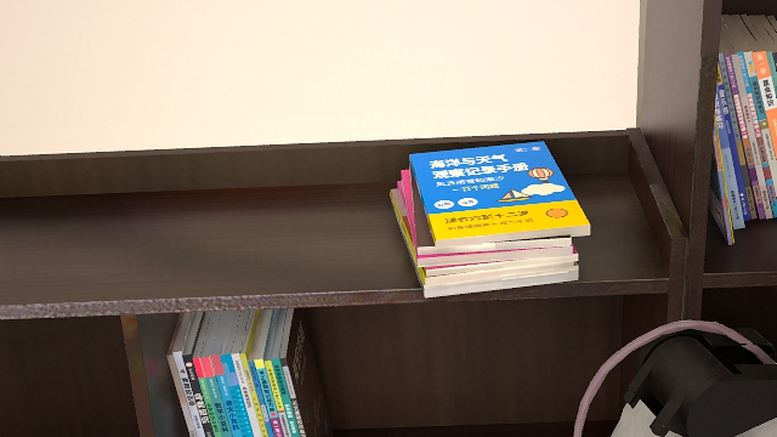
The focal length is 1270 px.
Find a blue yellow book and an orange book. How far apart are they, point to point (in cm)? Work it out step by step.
Blue yellow book: pixel (526, 196), depth ~ 141.4 cm
Orange book: pixel (771, 107), depth ~ 142.5 cm
Gap across the image ~ 29.3 cm
Depth gap = 142.5 - 141.4 = 1.1 cm
Straight-line distance = sqrt(gap across the image**2 + depth gap**2) = sqrt(29.3**2 + 1.1**2) = 29.3 cm
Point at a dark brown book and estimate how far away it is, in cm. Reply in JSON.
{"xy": [299, 362], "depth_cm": 162.6}
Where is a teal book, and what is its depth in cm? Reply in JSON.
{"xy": [206, 364], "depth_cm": 154.4}
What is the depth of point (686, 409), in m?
1.057
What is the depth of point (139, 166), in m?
1.623
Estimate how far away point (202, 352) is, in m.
1.552
